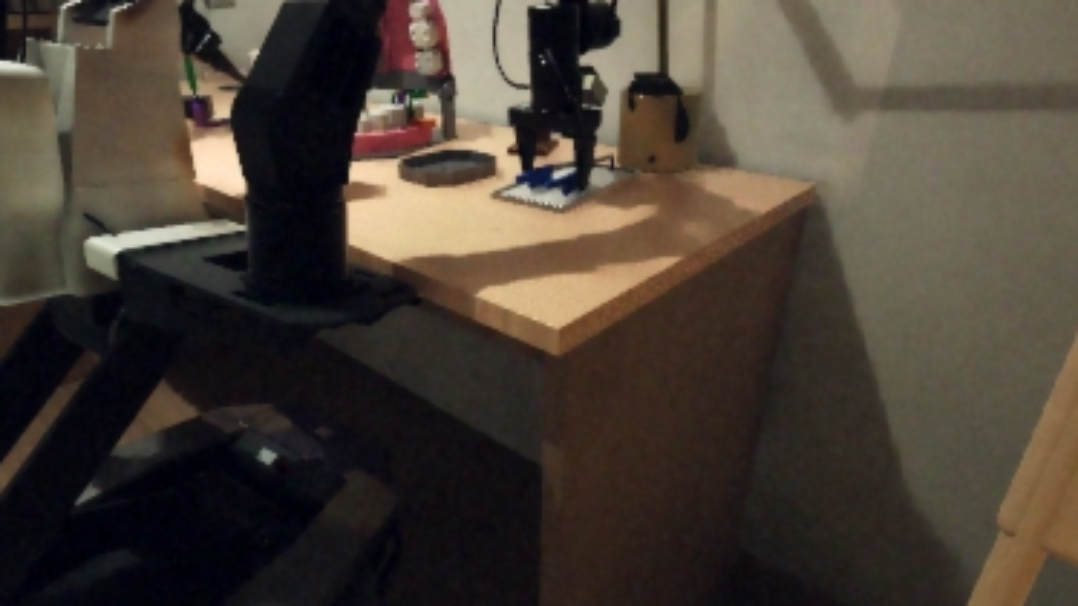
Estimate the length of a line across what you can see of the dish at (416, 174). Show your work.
Real span ≈ 12.8 cm
Opposite edges: (398, 168), (495, 168)
Span in the image = 495 − 398 = 97 px
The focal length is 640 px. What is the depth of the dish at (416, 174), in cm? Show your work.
Distance from the camera = focal length × real span ÷ span in the image = 640 × 12.8 ÷ 97 = 84.5 cm
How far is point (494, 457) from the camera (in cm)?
149.6
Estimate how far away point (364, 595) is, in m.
0.850
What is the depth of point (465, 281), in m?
0.559
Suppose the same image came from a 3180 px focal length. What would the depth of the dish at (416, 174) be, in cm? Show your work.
Distance from the camera = focal length × real span ÷ span in the image = 3180 × 12.8 ÷ 97 = 419.6 cm
